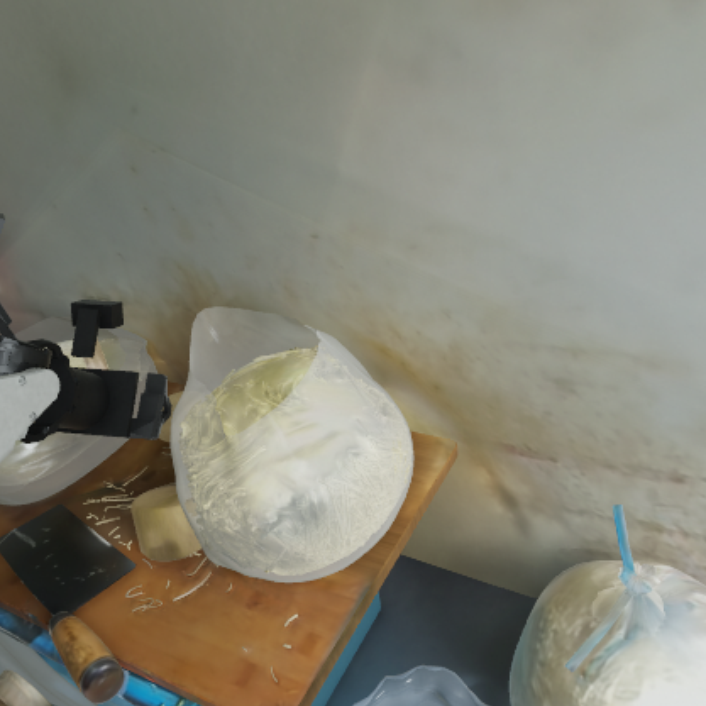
Estimate how far from the lens the surface at (95, 305) is. [millimeters] Leave out the unit.
619

Farther one, the large clear plastic bag near (339, 507) or the dark cleaver near (48, 559)?
dark cleaver

What's the distance to the surface at (241, 612) from the camera position? [millimeters] Leave out the unit.
545

From this vantage point, how far off is the surface at (412, 503)? [millimeters] Leave out the unit.
618

What's the depth to the surface at (70, 632)? [millimeters] Leave out the unit.
537

Distance, the large clear plastic bag near (339, 507) to the dark cleaver near (48, 559)? [millimeters] Leave out the unit.
345

Out of the surface at (305, 353) and the surface at (337, 635), which one is the farther away?
surface at (305, 353)

So how far away from us is the surface at (168, 612) in this picture? [millimeters] Leave out the unit.
561

